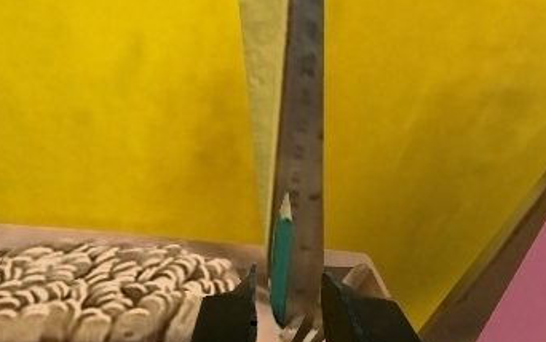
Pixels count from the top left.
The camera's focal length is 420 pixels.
The surface at (344,322) lies at a distance from the surface at (149,317) of about 0.08 meters.
Seen from the camera, the green pencil seen at (281,246) lies at a depth of 0.15 meters.
Seen from the camera, the surface at (382,331) lies at a depth of 0.08 meters.
The real-world distance between the surface at (198,302) and the green pencil seen at (281,246) is approximately 0.04 meters.
